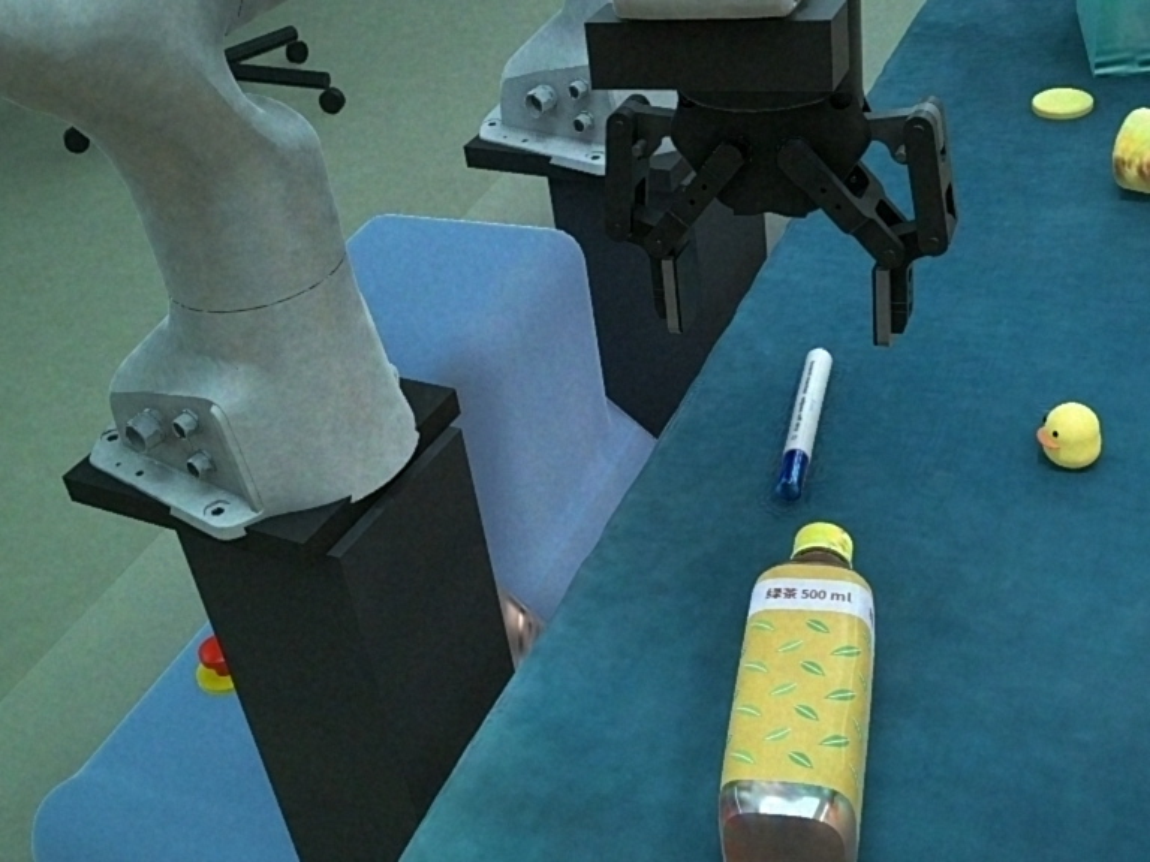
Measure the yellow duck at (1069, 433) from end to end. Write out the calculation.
Actual span ≈ 3.8 cm
Endpoints: (1055, 407), (1087, 465)
Span in the image = √((1087 - 1055)² + (465 - 407)²) = 66 px
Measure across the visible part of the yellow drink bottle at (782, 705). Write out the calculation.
Actual span ≈ 6.4 cm
Endpoints: (732, 701), (869, 713)
Span in the image = √((869 - 732)² + (713 - 701)²) = 138 px
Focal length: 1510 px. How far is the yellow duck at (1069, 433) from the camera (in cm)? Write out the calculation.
Distance = focal length × actual span / span in the image = 1510 × 3.8 / 66 = 86.9 cm
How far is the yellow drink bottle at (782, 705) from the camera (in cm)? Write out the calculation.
Distance = focal length × actual span / span in the image = 1510 × 6.4 / 138 = 70.0 cm
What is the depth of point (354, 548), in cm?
92.7
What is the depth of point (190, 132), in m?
0.78
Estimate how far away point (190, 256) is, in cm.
84.4
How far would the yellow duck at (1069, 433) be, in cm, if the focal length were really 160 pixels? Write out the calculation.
Distance = focal length × actual span / span in the image = 160 × 3.8 / 66 = 9.2 cm
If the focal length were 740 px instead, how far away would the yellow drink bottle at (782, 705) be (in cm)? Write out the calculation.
Distance = focal length × actual span / span in the image = 740 × 6.4 / 138 = 34.3 cm
